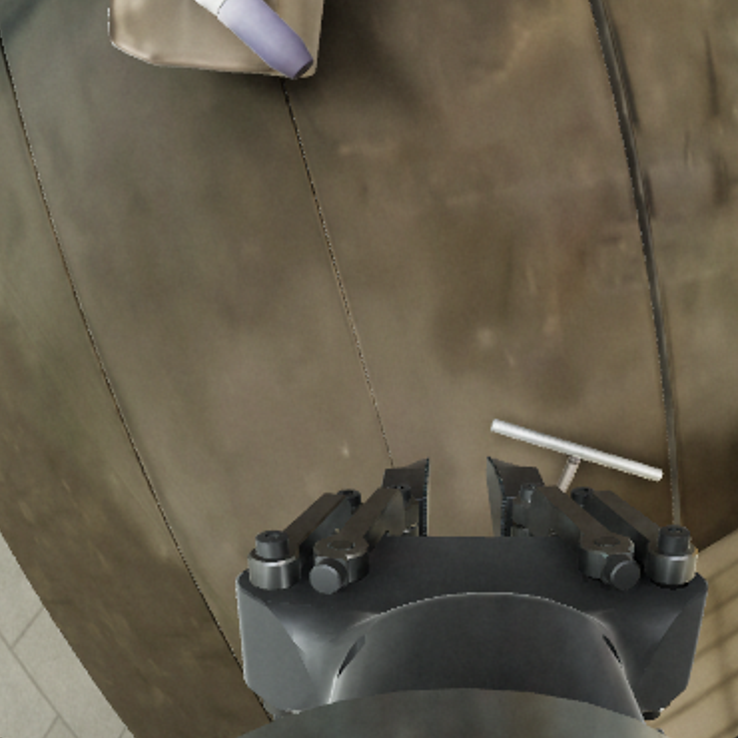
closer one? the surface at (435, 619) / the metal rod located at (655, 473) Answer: Of the two, the surface at (435, 619) and the metal rod located at (655, 473), the one nearest the camera is the surface at (435, 619).
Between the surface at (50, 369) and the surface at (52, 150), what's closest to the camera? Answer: Of the surface at (50, 369) and the surface at (52, 150), the camera is closer to the surface at (52, 150).
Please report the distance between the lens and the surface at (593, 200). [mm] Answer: From the viewpoint of this photo, the surface at (593, 200) is 296 millimeters away.
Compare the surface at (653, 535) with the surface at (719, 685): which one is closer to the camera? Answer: From the camera's viewpoint, the closer of the surface at (653, 535) and the surface at (719, 685) is the surface at (653, 535).
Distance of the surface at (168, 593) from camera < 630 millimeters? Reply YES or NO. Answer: YES
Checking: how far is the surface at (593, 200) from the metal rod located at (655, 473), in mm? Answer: Taking depth into account, the surface at (593, 200) and the metal rod located at (655, 473) are 149 millimeters apart.
